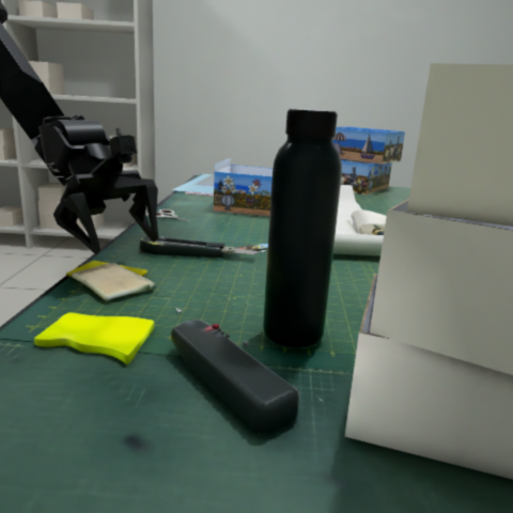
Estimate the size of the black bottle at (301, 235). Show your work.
Actual size ≈ 21.8 cm
Opposite edges: (293, 348), (309, 136)
Size in pixels = sqrt((309 - 293)^2 + (348 - 136)^2) = 213 px
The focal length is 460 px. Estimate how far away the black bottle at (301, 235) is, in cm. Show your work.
Depth = focal length * actual size / size in pixels = 460 * 21.8 / 213 = 47.1 cm
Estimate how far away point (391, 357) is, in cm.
34.1
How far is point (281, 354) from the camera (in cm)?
49.1
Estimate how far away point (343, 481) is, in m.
0.329
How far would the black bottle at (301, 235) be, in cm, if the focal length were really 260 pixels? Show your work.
Depth = focal length * actual size / size in pixels = 260 * 21.8 / 213 = 26.6 cm
